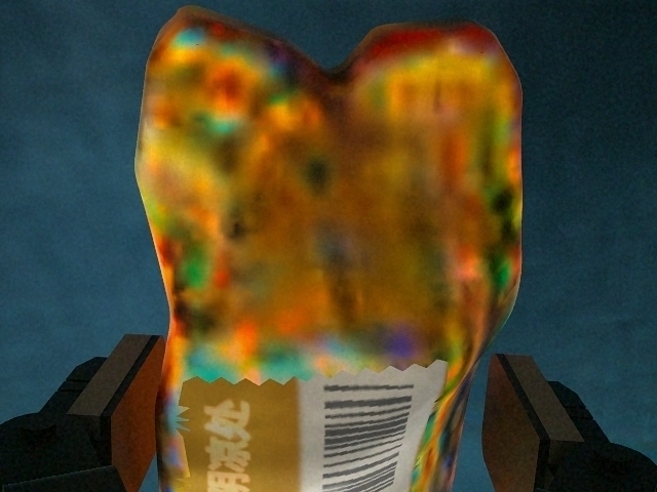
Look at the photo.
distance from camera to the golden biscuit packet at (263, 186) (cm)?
12cm

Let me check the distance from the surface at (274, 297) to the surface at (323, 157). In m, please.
0.02m

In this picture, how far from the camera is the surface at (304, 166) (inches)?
5in

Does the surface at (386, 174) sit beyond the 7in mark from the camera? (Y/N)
N

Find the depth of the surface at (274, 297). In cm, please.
12cm

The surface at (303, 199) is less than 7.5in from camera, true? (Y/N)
Y

